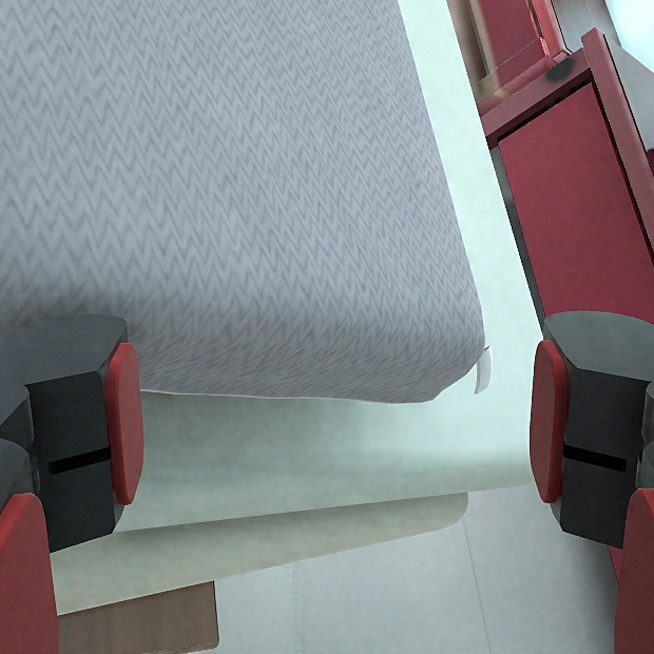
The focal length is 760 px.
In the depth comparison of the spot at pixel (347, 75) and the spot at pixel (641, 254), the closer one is the spot at pixel (347, 75).
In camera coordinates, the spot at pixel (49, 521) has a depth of 158 mm.
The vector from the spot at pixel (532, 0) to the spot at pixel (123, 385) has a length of 2015 mm.
